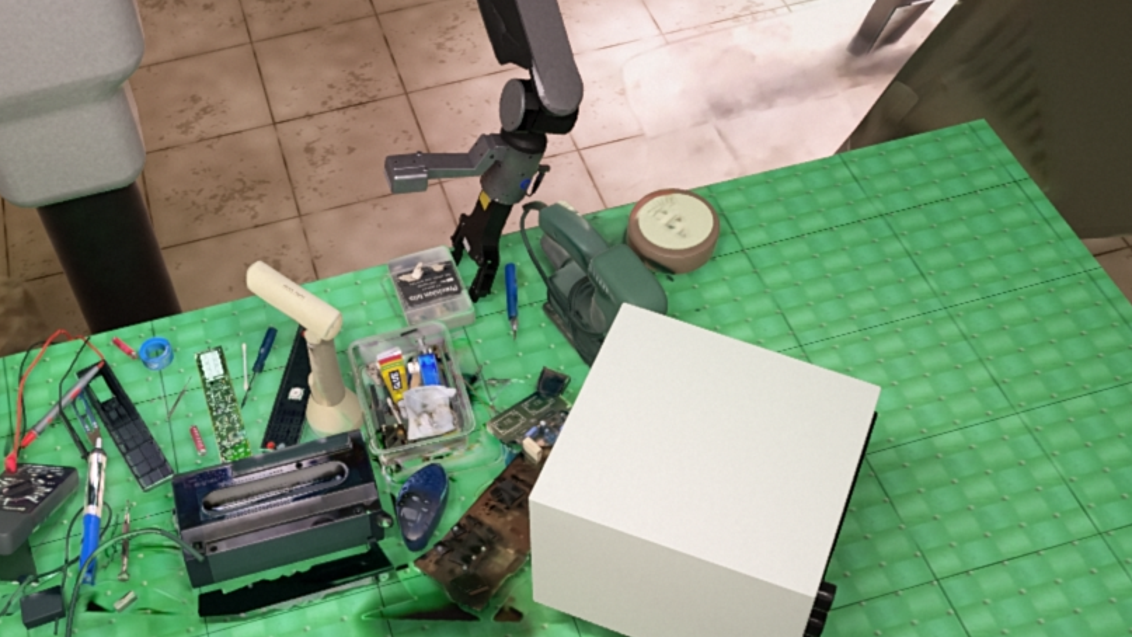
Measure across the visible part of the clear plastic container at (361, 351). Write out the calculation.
Actual span ~ 12.4 cm
Edge pixels: (359, 406), (462, 380)
Apparent span = sqrt((462 - 359)**2 + (406 - 380)**2) = 106 px
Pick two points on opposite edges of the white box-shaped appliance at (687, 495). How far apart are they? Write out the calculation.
Actual span ~ 26.1 cm
Edge pixels: (552, 450), (835, 545)
Apparent span = sqrt((835 - 552)**2 + (545 - 450)**2) = 299 px
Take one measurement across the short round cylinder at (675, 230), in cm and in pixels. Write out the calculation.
Actual span ~ 11.4 cm
Edge pixels: (628, 223), (718, 238)
Apparent span = sqrt((718 - 628)**2 + (238 - 223)**2) = 91 px
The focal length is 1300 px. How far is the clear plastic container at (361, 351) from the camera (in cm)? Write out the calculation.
Depth = focal length * actual span / apparent span = 1300 * 12.4 / 106 = 152.1 cm
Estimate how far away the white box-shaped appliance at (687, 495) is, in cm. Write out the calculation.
Depth = focal length * actual span / apparent span = 1300 * 26.1 / 299 = 113.5 cm
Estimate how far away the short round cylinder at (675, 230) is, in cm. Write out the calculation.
Depth = focal length * actual span / apparent span = 1300 * 11.4 / 91 = 162.9 cm
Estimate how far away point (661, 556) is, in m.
1.15
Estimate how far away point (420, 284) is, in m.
1.64
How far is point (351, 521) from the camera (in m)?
1.41
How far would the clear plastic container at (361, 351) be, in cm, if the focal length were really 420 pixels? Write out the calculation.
Depth = focal length * actual span / apparent span = 420 * 12.4 / 106 = 49.1 cm
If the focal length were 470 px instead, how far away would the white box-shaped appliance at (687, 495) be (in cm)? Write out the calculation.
Depth = focal length * actual span / apparent span = 470 * 26.1 / 299 = 41.0 cm
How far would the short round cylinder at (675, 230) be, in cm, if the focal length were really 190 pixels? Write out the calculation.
Depth = focal length * actual span / apparent span = 190 * 11.4 / 91 = 23.8 cm
